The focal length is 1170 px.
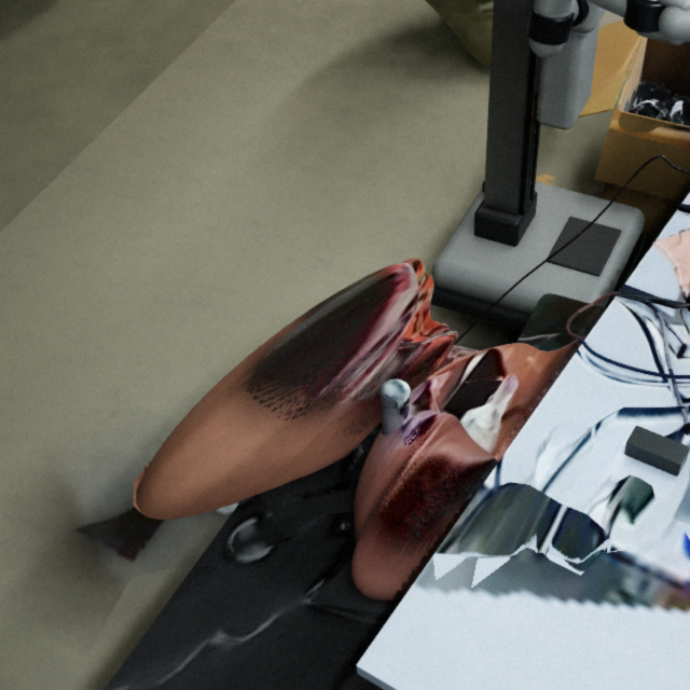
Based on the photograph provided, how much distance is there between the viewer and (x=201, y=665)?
2.114 m

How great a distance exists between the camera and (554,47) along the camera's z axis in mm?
2578

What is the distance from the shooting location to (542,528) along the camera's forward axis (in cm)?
189.7

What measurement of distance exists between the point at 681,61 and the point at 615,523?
2184mm

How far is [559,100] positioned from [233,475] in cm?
122.4

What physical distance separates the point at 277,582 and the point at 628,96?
1.949 metres

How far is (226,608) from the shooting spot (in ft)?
7.191

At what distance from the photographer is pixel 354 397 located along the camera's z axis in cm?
230.9

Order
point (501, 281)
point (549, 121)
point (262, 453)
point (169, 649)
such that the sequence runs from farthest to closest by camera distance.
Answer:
point (501, 281), point (549, 121), point (262, 453), point (169, 649)

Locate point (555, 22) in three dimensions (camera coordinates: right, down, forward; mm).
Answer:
(457, -700, 2525)

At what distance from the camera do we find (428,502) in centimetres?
215.9

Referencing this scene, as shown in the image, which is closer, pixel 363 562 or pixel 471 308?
pixel 363 562

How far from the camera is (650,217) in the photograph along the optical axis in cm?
342.1

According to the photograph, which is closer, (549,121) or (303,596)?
(303,596)

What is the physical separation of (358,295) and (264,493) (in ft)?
1.471

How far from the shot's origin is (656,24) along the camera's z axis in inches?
90.99

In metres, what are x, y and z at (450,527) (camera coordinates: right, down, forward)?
(0.194, 0.337, 2.148)
